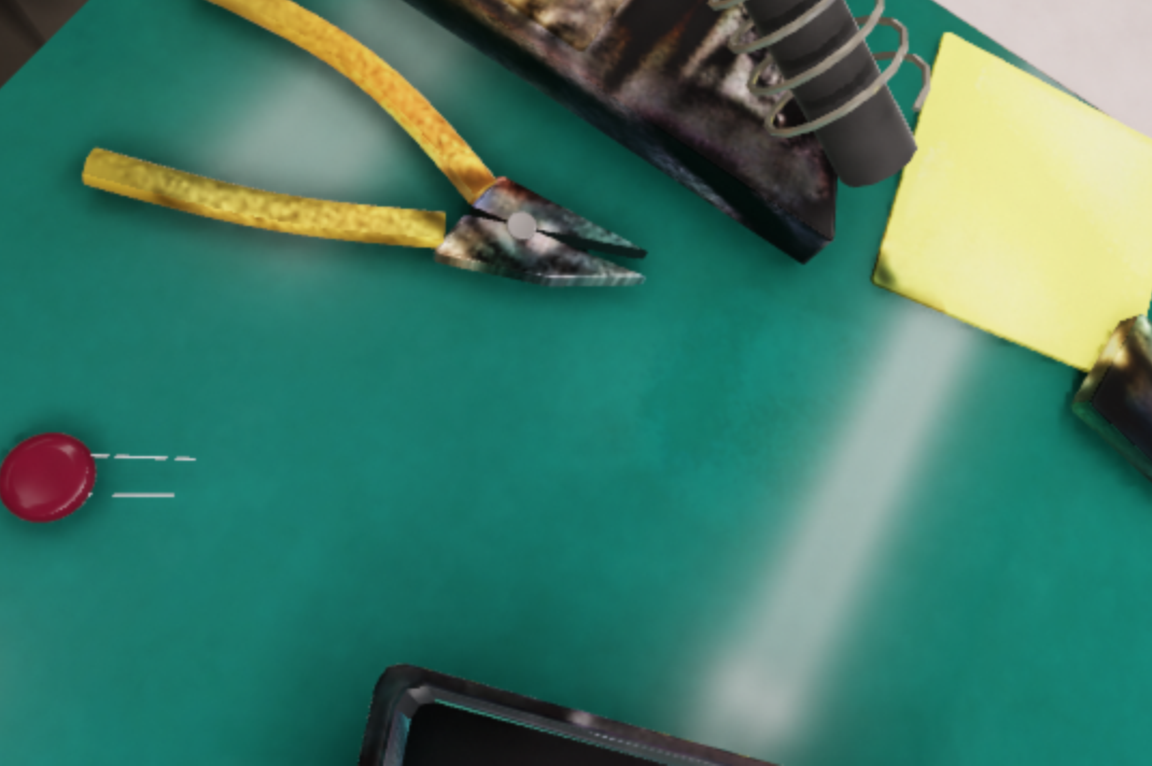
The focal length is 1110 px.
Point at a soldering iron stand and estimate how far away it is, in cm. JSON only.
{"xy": [677, 76], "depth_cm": 29.8}
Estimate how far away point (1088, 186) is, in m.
0.343
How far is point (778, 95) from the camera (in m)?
0.304
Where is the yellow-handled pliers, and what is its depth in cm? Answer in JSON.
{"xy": [500, 209], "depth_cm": 28.9}
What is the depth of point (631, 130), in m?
0.301
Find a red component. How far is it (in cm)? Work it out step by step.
Location: (67, 467)
Edges: (6, 457), (88, 498)
Apparent span = sqrt((88 - 6)^2 + (498 - 457)^2) = 92 px
Actual span: about 1.9 cm
Depth = focal length * actual span / apparent span = 1110 * 1.9 / 92 = 22.9 cm
